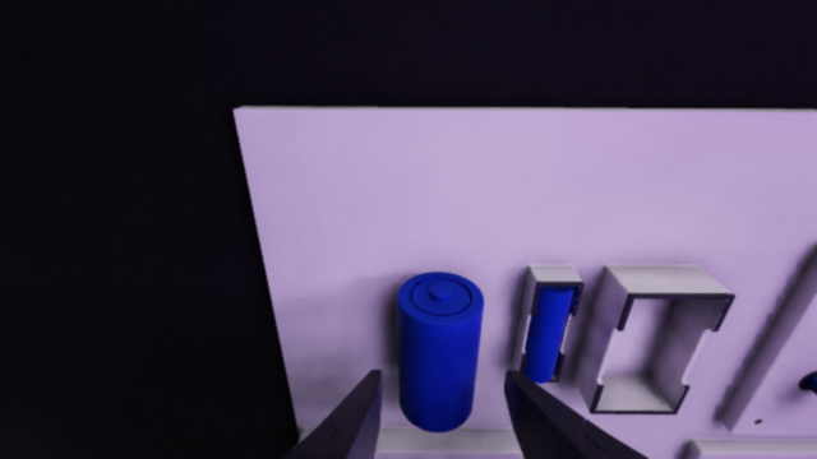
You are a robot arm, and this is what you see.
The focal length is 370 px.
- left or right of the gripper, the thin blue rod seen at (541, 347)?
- right
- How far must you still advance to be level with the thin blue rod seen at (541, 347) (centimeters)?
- 1.7 centimeters
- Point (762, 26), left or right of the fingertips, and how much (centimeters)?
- 10.1 centimeters to the right
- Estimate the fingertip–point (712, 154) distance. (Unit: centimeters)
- 12.6 centimeters
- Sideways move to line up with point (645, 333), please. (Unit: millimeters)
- 95 millimeters to the right
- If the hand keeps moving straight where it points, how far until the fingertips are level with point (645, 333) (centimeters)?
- 3.1 centimeters
